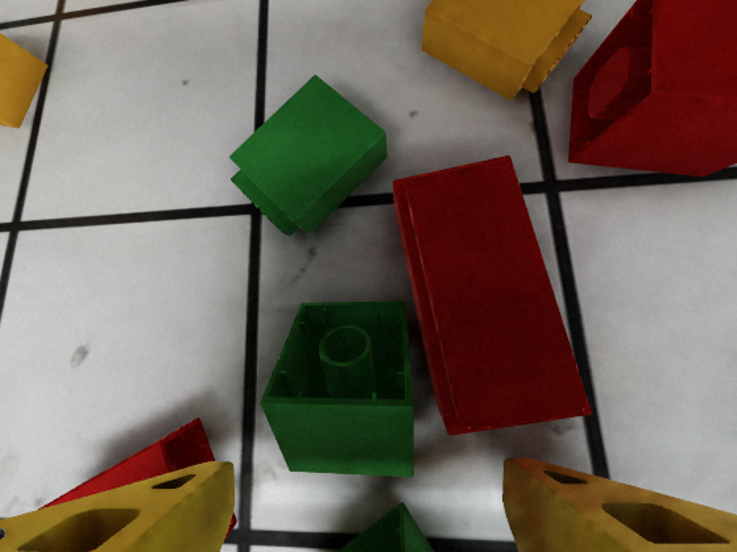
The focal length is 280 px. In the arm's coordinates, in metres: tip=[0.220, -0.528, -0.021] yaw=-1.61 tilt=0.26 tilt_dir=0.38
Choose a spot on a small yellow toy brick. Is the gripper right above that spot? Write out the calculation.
Small yellow toy brick: pixel (477, 33)
Where the gripper would land: (368, 468)
Gap right in the image ≈ 0.034 m
Gap up in the image ≈ 0.123 m
Image right, in the arm's axes = (cos(yaw), sin(yaw)) = (cos(-1.61), sin(-1.61)) = (-0.039, -0.999)
Image up, in the arm's axes = (-sin(yaw), cos(yaw)) = (0.999, -0.039)
Move = gap right × image right + gap up × image up = 0.034 × (-0.039, -0.999) + 0.123 × (0.999, -0.039) = (0.122, -0.039) m
Goal = tip + move = (0.220, -0.528) + (0.122, -0.039) = (0.342, -0.567) m
Distance to move = √(0.122² + (-0.039)²) = 0.128 m
Lined up (within 0.02 m)? 0.128 ≥ 0.02, so no
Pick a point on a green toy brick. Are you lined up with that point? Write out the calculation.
Green toy brick: pixel (297, 153)
Where the gripper would land: (368, 468)
Gap right in the image ≈ -0.020 m
Gap up in the image ≈ 0.086 m
Image right, in the arm's axes = (cos(yaw), sin(yaw)) = (cos(-1.61), sin(-1.61)) = (-0.039, -0.999)
Image up, in the arm's axes = (-sin(yaw), cos(yaw)) = (0.999, -0.039)
Move = gap right × image right + gap up × image up = -0.020 × (-0.039, -0.999) + 0.086 × (0.999, -0.039) = (0.087, 0.017) m
Goal = tip + move = (0.220, -0.528) + (0.087, 0.017) = (0.307, -0.511) m
Distance to move = √(0.087² + 0.017²) = 0.089 m
Lined up (within 0.02 m)? 0.089 ≥ 0.02, so no
